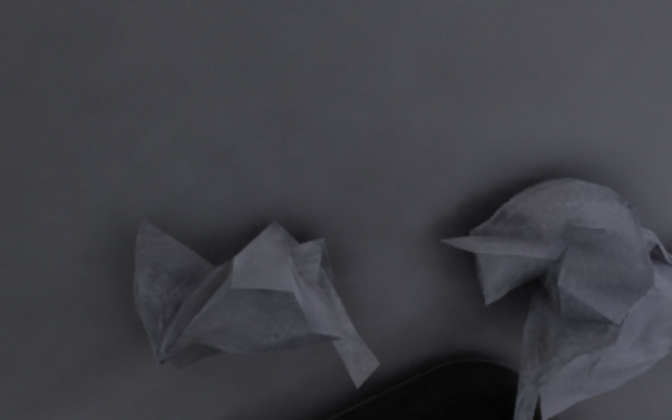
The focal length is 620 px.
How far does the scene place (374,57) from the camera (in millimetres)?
177

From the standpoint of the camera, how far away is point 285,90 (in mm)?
182

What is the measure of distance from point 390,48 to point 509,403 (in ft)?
0.416

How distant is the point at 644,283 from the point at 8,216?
202 millimetres

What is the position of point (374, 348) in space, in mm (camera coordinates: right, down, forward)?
(15, 53, 238)

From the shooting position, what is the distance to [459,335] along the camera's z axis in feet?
0.769

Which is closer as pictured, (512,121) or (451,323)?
(512,121)

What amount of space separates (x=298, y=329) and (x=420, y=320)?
7.7 cm

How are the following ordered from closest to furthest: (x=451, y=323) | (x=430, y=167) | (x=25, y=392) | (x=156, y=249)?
1. (x=156, y=249)
2. (x=430, y=167)
3. (x=451, y=323)
4. (x=25, y=392)

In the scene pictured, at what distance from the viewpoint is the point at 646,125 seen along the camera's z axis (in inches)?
7.40

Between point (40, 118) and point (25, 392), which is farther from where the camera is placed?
point (25, 392)

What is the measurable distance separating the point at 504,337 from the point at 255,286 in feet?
0.380

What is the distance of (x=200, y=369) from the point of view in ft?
0.803

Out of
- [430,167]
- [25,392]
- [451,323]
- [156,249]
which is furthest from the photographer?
[25,392]

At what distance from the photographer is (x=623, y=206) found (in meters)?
0.179

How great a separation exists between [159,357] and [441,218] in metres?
0.099

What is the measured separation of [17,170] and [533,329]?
171mm

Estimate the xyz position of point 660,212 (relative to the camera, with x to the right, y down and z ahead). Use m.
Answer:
(0.107, 0.001, 0.204)

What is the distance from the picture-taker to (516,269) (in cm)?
19.3

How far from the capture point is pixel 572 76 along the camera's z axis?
0.589 feet

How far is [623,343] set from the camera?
0.607 feet

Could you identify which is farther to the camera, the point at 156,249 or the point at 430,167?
the point at 430,167

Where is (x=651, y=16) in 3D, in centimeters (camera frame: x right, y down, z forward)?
(8.7, -5.3, 17.0)
